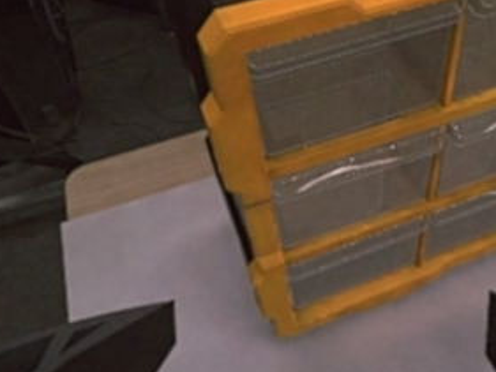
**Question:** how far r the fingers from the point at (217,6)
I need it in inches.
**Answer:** about 6.4 in

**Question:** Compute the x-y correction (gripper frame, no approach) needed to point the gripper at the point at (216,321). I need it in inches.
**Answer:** left: 4.0 in, down: 6.8 in

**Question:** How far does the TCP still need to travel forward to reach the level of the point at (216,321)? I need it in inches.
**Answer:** about 12.5 in

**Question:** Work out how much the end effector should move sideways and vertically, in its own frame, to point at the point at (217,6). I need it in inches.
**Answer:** left: 2.0 in, up: 3.1 in

